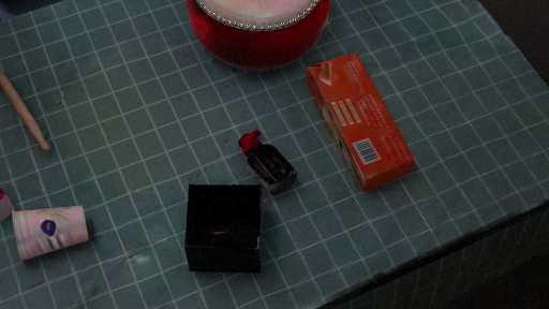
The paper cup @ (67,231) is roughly 0.06 meters across.
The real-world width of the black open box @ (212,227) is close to 0.11 meters.
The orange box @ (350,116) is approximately 0.09 meters in width.
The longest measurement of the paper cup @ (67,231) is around 0.10 meters.
